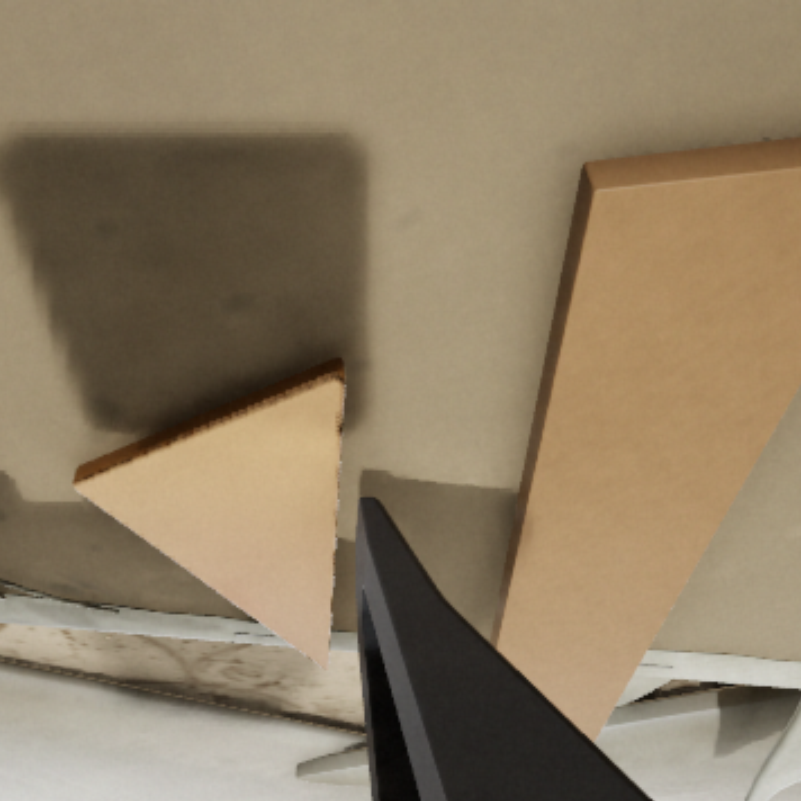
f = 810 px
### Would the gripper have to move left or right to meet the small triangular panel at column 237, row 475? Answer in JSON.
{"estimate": "right"}

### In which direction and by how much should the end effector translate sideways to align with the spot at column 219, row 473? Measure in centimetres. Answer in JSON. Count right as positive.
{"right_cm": 0.9}

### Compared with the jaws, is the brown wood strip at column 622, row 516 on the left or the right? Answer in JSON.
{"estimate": "right"}

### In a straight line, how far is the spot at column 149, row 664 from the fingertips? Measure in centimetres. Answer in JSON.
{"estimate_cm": 26.3}

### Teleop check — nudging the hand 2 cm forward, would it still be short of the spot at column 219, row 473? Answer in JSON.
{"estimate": false}

